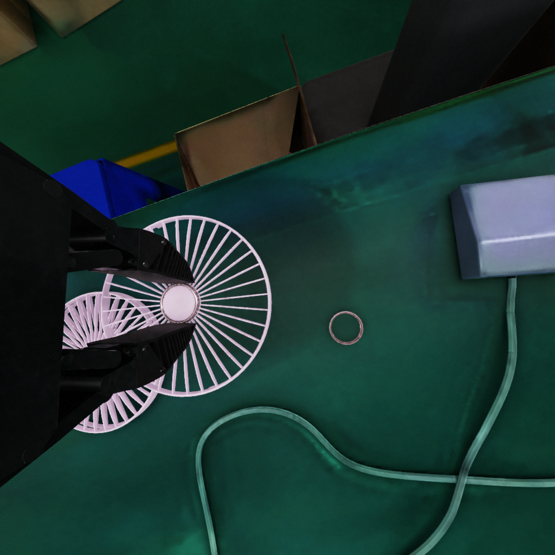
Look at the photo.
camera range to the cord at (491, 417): 19 cm
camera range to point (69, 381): 10 cm
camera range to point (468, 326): 21 cm
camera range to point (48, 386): 6 cm
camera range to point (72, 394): 9 cm
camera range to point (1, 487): 25 cm
